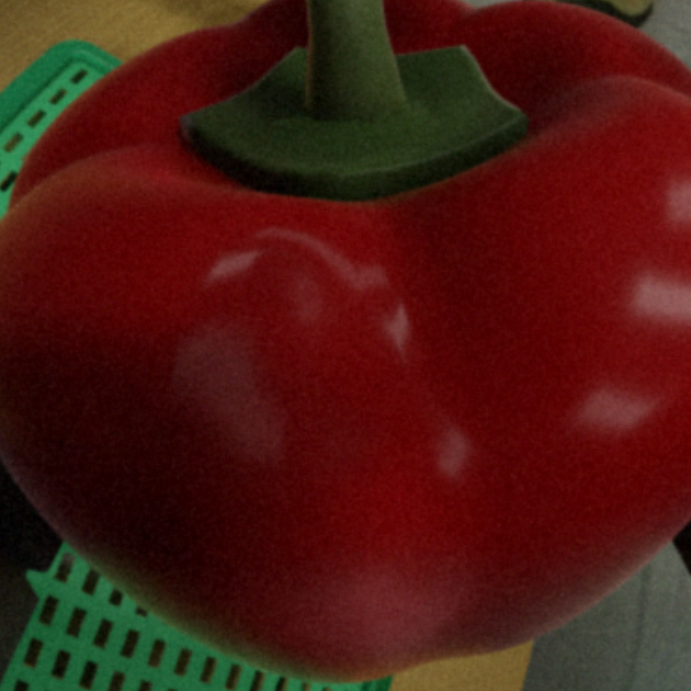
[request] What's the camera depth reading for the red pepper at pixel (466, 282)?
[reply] Somewhere near 2.3 cm.
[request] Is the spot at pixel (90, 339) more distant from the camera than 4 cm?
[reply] no
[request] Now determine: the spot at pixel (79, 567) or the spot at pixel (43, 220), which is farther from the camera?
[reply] The spot at pixel (79, 567) sits farther back.
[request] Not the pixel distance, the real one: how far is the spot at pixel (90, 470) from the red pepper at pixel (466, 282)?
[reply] The distance is about 1.8 cm.
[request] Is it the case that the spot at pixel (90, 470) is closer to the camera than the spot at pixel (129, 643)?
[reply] yes
